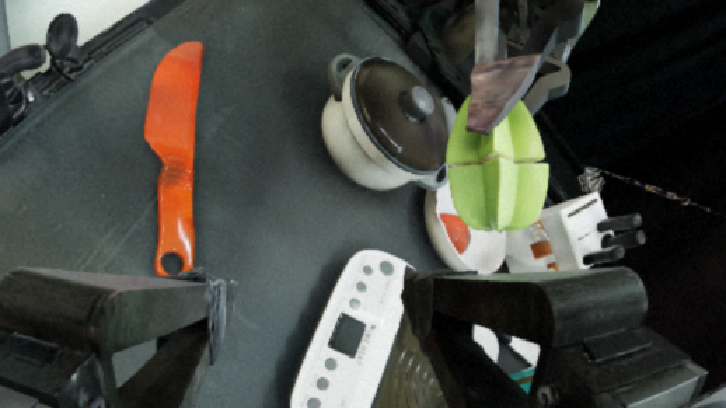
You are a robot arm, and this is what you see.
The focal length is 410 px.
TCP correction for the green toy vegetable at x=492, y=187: 7.7 centimetres right, 2.1 centimetres up.
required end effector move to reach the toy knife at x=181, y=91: 10.6 centimetres left, 6.6 centimetres up, 18.0 centimetres forward.
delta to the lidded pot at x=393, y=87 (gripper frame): 6.1 centimetres right, 6.9 centimetres up, 22.1 centimetres forward.
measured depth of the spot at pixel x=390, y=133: 30.9 centimetres.
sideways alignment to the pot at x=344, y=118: 1.9 centimetres right.
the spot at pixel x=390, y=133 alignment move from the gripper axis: 5.4 centimetres right, 3.3 centimetres up.
